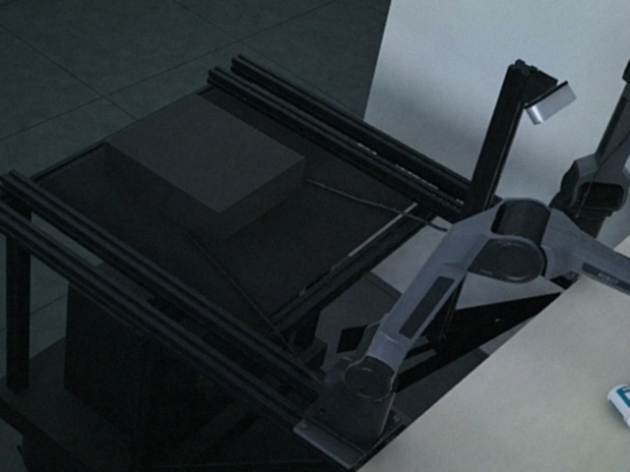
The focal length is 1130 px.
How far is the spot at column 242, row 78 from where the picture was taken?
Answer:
approximately 2.27 m
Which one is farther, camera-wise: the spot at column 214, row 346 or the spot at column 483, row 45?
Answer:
the spot at column 483, row 45
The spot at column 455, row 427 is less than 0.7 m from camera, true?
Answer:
no
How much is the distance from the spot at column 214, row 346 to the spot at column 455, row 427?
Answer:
approximately 0.57 m
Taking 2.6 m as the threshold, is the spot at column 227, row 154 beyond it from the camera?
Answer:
no
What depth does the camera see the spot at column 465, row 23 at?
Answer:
approximately 2.49 m
